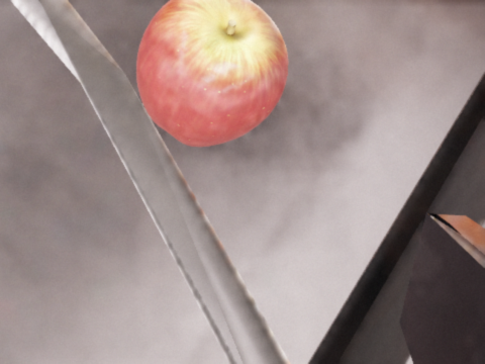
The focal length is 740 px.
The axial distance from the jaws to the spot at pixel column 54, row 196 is 236 mm.
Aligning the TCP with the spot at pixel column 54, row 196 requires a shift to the left.
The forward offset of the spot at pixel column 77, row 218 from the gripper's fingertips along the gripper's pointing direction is 228 mm.
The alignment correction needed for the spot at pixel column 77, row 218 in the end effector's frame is 42 mm left and 137 mm down.
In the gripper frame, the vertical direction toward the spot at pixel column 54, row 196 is down.
